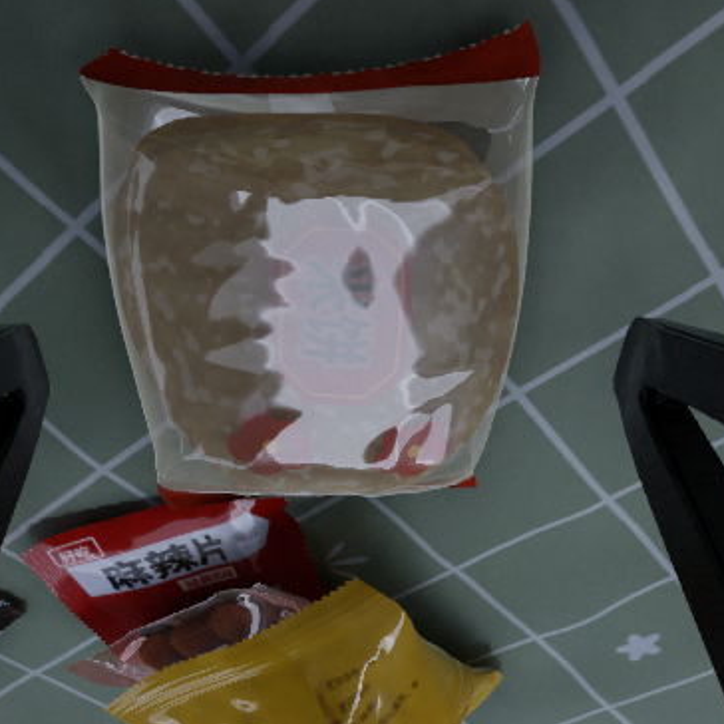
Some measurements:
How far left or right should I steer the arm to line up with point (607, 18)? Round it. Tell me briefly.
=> Just about 0.05 metres to the right.
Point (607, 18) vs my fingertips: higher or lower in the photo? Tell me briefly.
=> Point (607, 18) is higher in the photo.
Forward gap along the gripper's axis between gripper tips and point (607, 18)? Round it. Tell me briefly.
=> 0.03 metres in the pointing direction.
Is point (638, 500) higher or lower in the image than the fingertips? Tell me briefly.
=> Point (638, 500) is lower in the image.
